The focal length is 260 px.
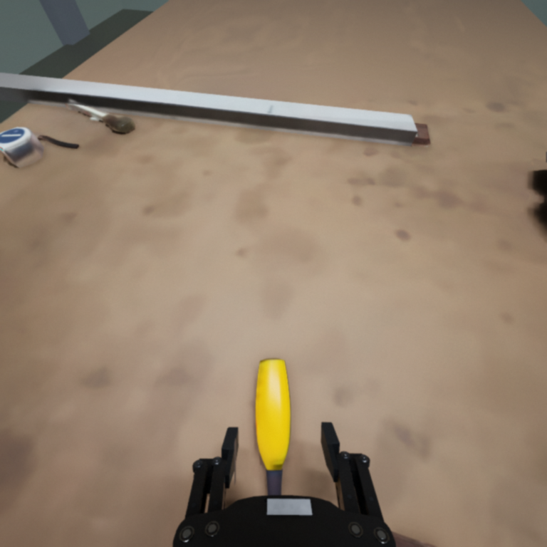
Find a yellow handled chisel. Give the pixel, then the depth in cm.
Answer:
[268, 387], 22.9 cm

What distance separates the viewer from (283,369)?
0.24 metres

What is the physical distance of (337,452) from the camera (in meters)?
0.16

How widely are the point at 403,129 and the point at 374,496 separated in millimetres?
506

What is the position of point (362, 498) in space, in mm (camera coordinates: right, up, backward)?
(48, -122, -141)

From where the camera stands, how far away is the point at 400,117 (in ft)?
1.51

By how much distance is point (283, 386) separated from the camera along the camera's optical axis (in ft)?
0.76

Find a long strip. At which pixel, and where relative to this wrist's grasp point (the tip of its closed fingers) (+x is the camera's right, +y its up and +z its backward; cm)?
(397, 124), offset (21.0, 37.0, -27.2)

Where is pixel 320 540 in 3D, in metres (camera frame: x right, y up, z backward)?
(0.019, -0.108, -0.105)

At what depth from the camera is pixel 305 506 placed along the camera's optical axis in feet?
0.39

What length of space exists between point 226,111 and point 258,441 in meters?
0.51

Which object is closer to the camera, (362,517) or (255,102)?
(362,517)

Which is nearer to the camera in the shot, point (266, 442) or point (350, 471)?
point (350, 471)

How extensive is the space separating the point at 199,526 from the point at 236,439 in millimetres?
63

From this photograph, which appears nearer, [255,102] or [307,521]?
[307,521]

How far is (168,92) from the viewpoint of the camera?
1.631 ft

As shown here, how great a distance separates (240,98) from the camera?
0.49m

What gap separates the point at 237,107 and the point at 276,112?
7.2 centimetres

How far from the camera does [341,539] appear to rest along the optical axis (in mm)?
105
